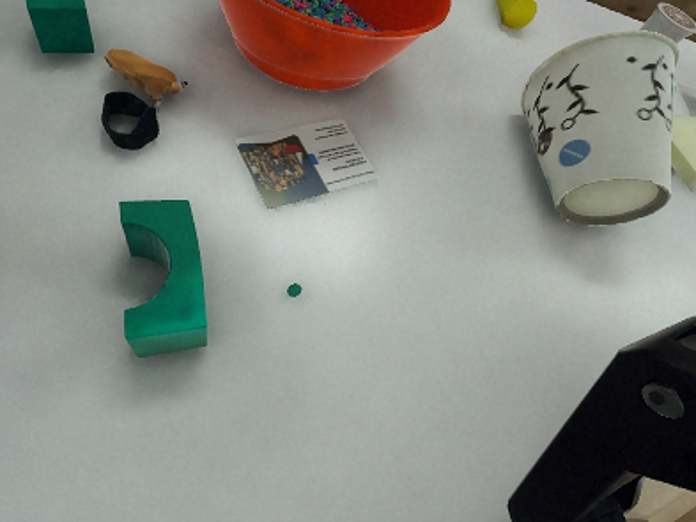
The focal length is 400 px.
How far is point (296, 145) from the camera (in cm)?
25.5
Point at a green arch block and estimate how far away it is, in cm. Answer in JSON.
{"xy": [167, 314], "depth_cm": 15.6}
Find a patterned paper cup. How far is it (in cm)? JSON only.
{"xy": [611, 99], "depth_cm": 25.9}
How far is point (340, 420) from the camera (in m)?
0.184
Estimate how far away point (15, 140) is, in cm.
20.8
